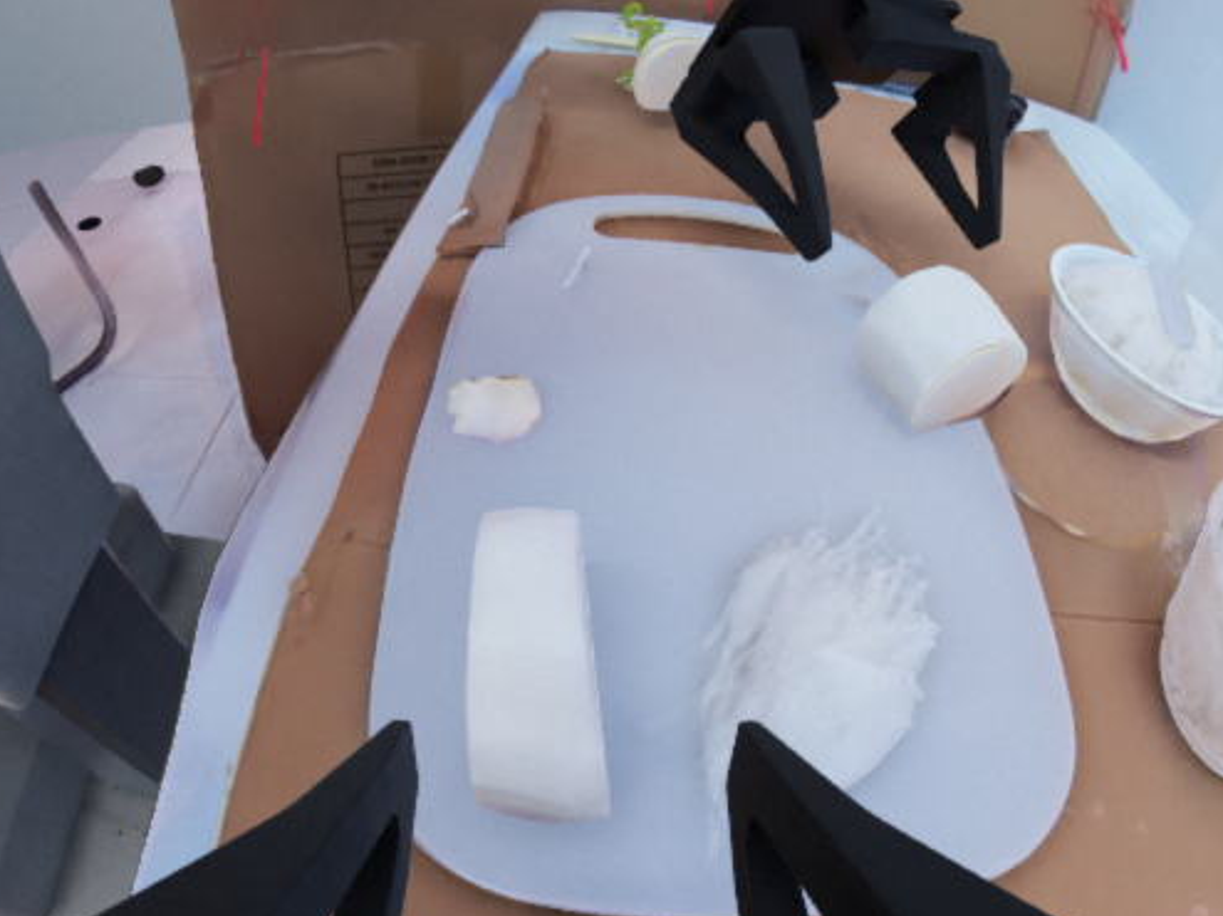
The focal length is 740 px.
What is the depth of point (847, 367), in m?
0.276
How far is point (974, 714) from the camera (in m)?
0.193
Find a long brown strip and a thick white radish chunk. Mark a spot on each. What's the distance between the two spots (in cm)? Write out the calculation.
Long brown strip: pixel (503, 159), depth ≈ 35.4 cm
Thick white radish chunk: pixel (526, 610), depth ≈ 14.5 cm
Difference across the image ≈ 21.3 cm
Depth difference = 35.4 - 14.5 = 20.9 cm
Total distance = √(difference across the image² + depth difference²) = √(21.3² + 20.9²) = 29.8 cm
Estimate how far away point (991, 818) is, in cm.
17.4
